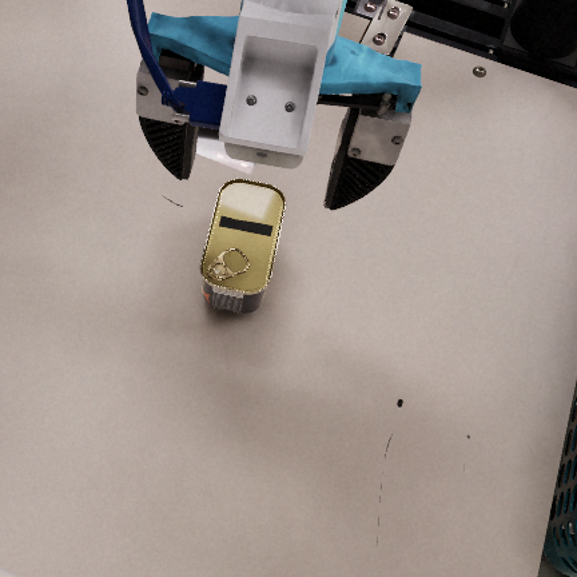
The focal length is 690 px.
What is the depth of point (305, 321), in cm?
56.9
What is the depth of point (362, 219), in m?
0.611
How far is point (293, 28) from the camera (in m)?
0.330
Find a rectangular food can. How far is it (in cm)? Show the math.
Location: (245, 210)
Opposite edges: (227, 309), (254, 180)
Apparent size = sqrt((254 - 227)^2 + (309 - 180)^2) = 132 px
Real size ≈ 10.8 cm
Depth = focal length * real size / apparent size = 690 * 10.8 / 132 = 56.5 cm
